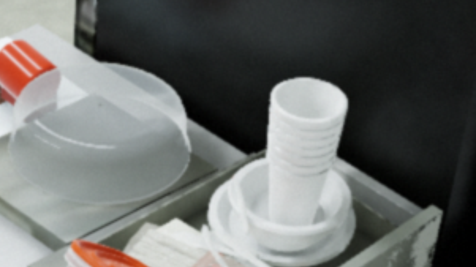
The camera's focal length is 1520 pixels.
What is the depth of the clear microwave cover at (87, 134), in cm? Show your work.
Physical span ~ 23.4 cm
Endpoints: (11, 134), (186, 134)
Span in pixels = 186 - 11 = 175 px
Distance = focal length * physical span / span in pixels = 1520 * 23.4 / 175 = 203.2 cm
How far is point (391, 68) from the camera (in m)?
1.917
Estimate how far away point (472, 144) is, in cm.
191.0
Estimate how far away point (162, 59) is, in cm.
224.0
